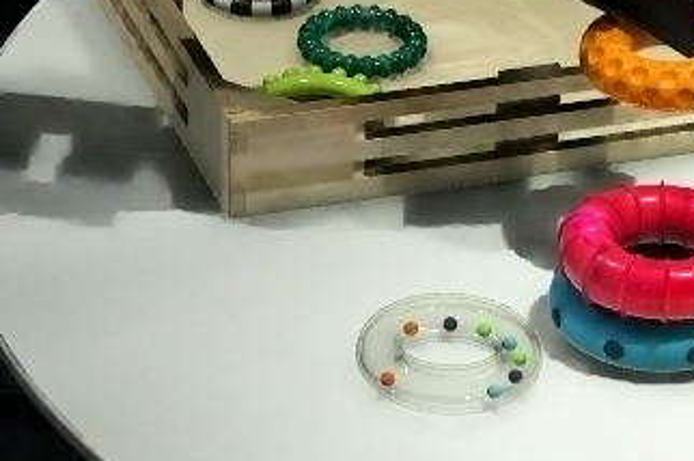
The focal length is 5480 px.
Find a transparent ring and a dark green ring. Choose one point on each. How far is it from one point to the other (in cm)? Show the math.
Transparent ring: pixel (488, 332), depth ~ 247.3 cm
Dark green ring: pixel (309, 35), depth ~ 271.2 cm
Gap in the image plane ~ 17.2 cm
Depth gap = 271.2 - 247.3 = 23.9 cm
Straight-line distance = sqrt(gap in the image plane**2 + depth gap**2) = sqrt(17.2**2 + 23.9**2) = 29.4 cm
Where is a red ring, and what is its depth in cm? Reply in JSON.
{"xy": [667, 214], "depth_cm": 251.2}
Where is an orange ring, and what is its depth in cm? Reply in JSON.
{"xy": [613, 63], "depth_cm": 250.5}
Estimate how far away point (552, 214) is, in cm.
260.0
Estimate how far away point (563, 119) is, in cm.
262.0
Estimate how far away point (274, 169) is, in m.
2.572
